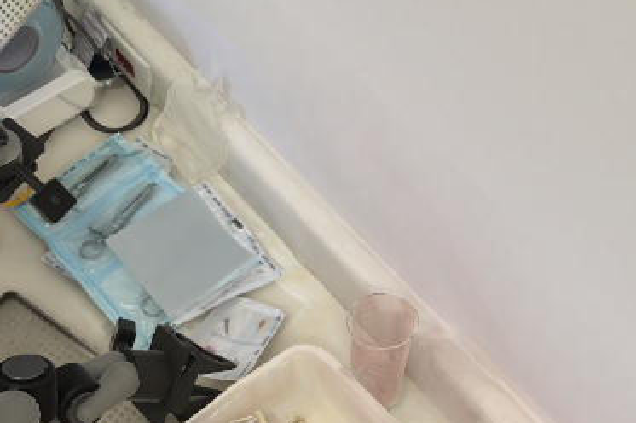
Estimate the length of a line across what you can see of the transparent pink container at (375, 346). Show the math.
Physical span ~ 6.5 cm
Edges: (349, 340), (407, 355)
Span in the image = sqrt((407 - 349)**2 + (355 - 340)**2) = 60 px
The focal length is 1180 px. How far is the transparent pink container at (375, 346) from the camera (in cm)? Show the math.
Depth = focal length * physical span / span in the image = 1180 * 6.5 / 60 = 127.8 cm
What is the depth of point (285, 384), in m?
1.377
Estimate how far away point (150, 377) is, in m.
1.294
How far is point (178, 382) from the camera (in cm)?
131.0
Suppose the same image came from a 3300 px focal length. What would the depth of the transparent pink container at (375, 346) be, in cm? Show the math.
Depth = focal length * physical span / span in the image = 3300 * 6.5 / 60 = 357.5 cm
